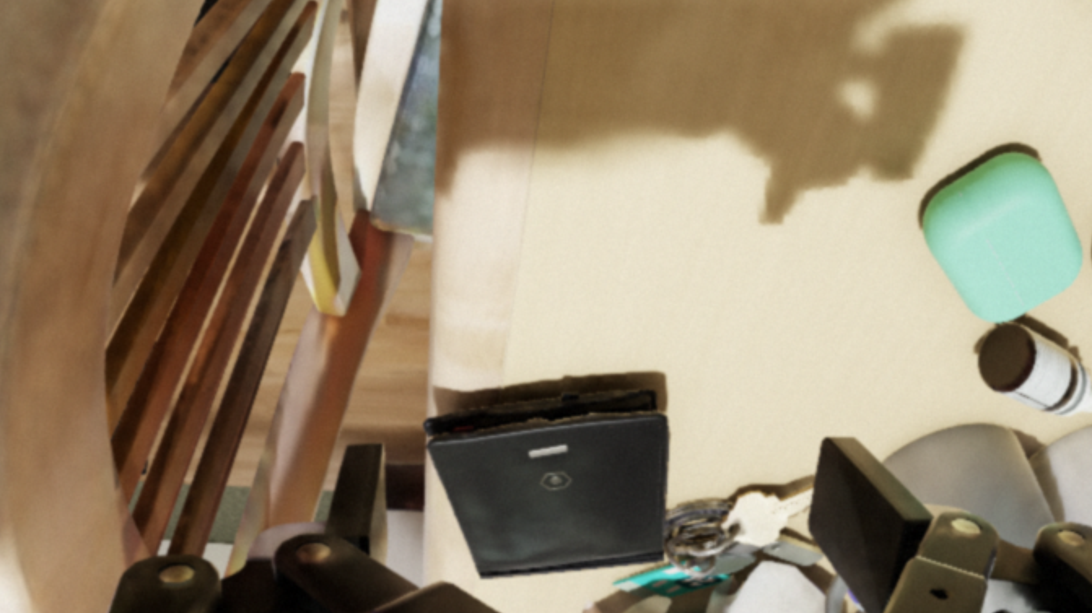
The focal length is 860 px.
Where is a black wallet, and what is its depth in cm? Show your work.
Position in the image: (518, 469)
Edges: (446, 494), (668, 471)
Apparent size = √((668 - 446)² + (494 - 471)²) = 223 px
Actual size ≈ 8.1 cm
Depth = focal length · actual size / apparent size = 860 · 8.1 / 223 = 31.2 cm
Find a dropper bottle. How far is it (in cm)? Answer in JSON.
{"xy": [1047, 384], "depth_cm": 26.2}
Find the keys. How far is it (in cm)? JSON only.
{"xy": [755, 529], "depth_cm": 35.9}
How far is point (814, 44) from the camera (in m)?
0.191
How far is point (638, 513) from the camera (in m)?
0.328
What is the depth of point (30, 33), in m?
0.084
